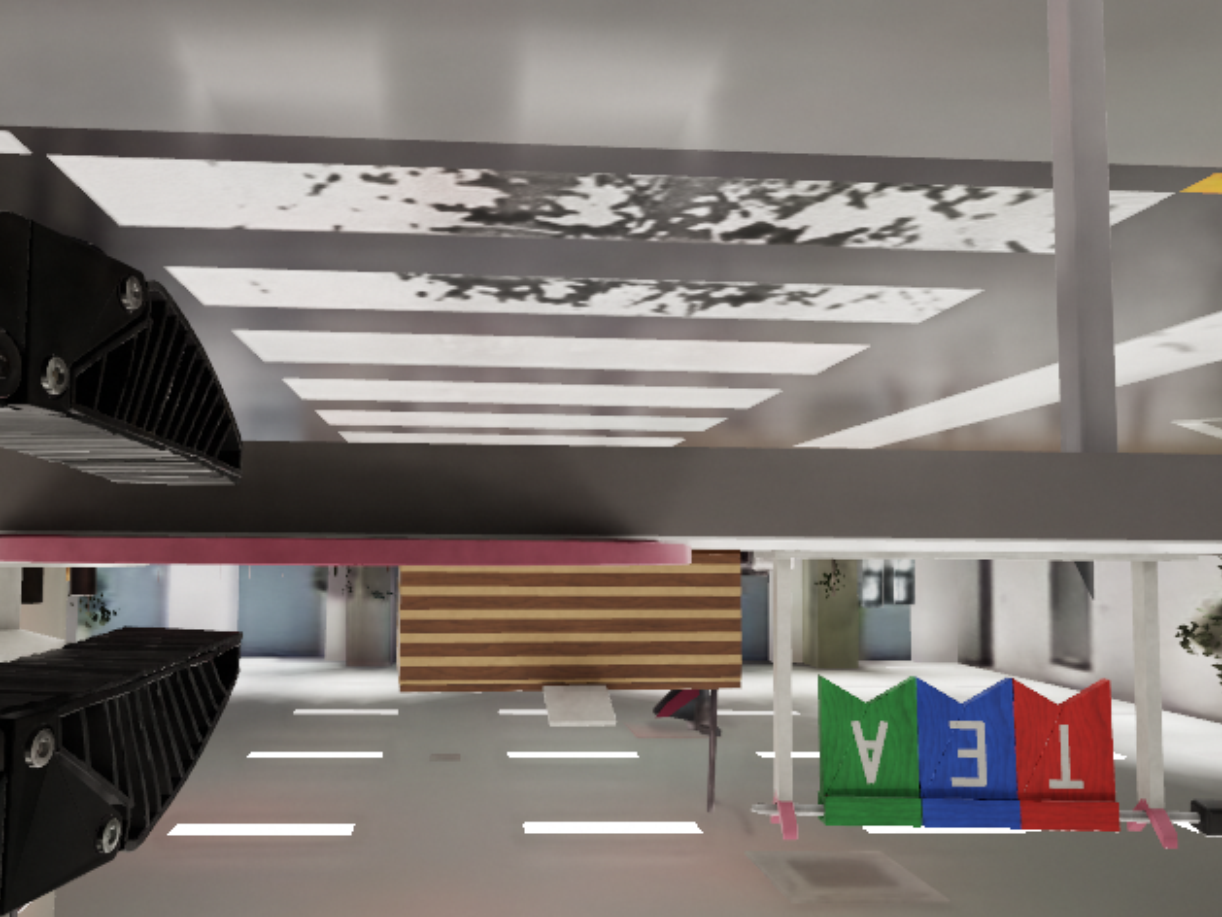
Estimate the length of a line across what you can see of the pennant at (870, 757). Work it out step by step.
Actual span ≈ 7.0 cm
Edge pixels: (870, 699), (870, 825)
Span in the image = 825 − 699 = 126 px
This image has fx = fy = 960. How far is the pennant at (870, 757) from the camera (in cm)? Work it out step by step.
Depth = focal length × actual span / span in the image = 960 × 7.0 / 126 = 53.3 cm
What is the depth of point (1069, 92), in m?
0.765
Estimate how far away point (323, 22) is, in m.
1.381
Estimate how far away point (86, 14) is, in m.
1.369
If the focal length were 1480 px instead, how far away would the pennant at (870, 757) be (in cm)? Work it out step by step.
Depth = focal length × actual span / span in the image = 1480 × 7.0 / 126 = 82.2 cm
